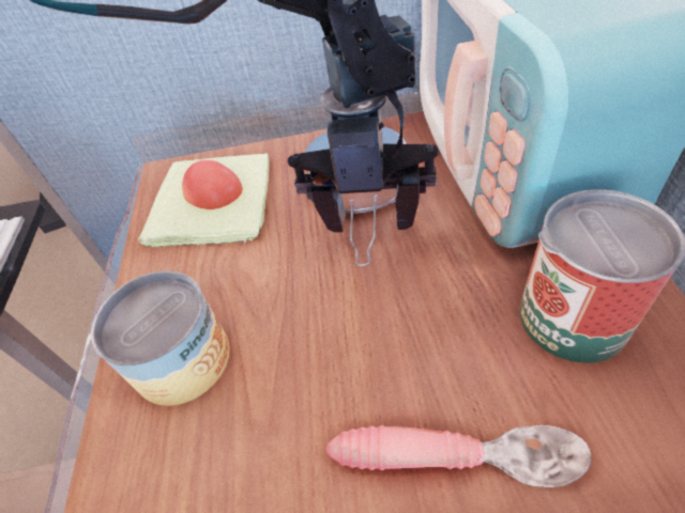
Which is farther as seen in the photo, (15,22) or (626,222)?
(15,22)

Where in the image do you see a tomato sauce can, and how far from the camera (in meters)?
(613,281), 0.222 meters

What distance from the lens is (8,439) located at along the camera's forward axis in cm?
107.0

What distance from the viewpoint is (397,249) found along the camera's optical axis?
0.357 m

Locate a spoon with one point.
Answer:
(537, 466)

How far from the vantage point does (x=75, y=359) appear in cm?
119.5

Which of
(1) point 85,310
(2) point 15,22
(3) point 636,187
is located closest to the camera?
(3) point 636,187

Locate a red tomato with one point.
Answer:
(219, 190)

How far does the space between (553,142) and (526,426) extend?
0.158 metres

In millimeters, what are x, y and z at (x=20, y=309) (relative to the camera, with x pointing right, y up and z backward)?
(-926, -153, -1333)

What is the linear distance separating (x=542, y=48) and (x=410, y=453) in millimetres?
219

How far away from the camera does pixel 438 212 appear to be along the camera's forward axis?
379mm

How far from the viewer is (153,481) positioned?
26.3 cm

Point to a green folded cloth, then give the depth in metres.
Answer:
(243,224), 0.385 metres

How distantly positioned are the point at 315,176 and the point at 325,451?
17.3 centimetres

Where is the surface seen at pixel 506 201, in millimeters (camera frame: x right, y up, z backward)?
(108, 36, -304)

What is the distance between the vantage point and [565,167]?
0.875 feet

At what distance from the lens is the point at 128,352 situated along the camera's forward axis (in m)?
0.266

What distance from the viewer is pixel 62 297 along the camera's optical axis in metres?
1.344

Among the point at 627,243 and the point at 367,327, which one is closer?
the point at 627,243

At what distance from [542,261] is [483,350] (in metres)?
0.072
